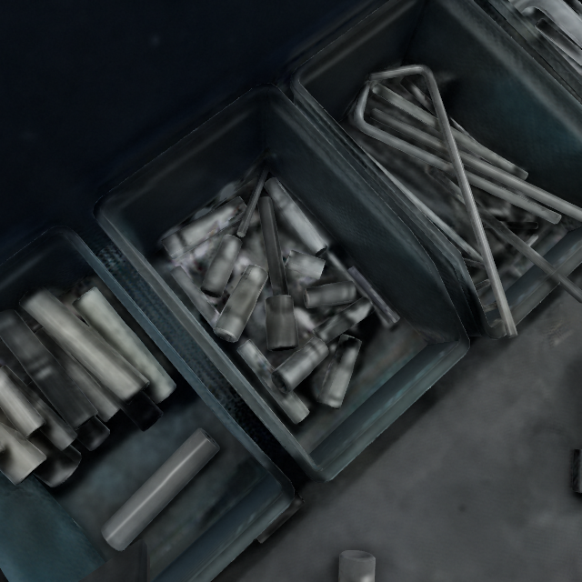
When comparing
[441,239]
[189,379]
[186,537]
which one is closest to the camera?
[189,379]

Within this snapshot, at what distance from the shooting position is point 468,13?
30.6cm

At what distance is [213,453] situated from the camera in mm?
314

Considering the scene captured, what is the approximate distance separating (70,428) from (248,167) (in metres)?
0.198

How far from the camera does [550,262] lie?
1.079ft

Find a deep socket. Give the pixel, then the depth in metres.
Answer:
(140,504), 0.301 metres

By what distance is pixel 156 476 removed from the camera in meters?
0.307

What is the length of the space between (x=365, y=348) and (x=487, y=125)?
177 millimetres

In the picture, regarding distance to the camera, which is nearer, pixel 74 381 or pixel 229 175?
pixel 74 381

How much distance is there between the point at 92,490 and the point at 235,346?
0.125m

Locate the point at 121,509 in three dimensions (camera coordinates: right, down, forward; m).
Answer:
(-0.101, 0.130, 0.304)

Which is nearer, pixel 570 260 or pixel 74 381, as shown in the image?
pixel 74 381

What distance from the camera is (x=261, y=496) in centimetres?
29.7

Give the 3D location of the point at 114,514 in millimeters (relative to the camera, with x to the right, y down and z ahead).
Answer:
(-106, 134, 307)

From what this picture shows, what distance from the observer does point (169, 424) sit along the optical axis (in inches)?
12.90

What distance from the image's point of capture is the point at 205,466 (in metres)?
0.326

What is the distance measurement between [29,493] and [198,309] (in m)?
0.143

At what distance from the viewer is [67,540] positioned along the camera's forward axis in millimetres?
293
